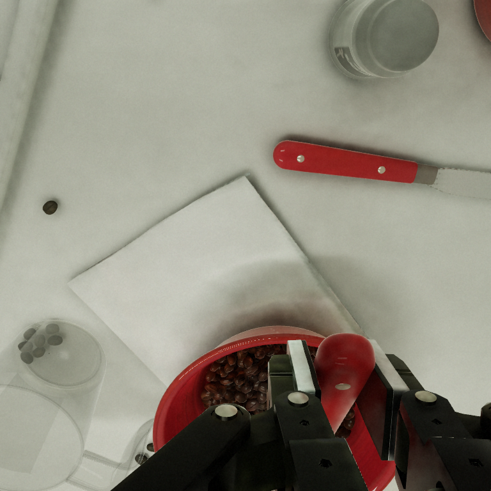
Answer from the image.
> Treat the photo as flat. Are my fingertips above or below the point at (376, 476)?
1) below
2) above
2
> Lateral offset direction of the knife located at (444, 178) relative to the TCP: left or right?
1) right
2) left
1
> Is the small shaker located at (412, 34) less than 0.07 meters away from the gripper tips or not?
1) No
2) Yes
1
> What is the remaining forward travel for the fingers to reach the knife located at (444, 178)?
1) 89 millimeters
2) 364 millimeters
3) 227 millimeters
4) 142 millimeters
4
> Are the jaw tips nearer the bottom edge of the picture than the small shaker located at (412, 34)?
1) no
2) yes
2
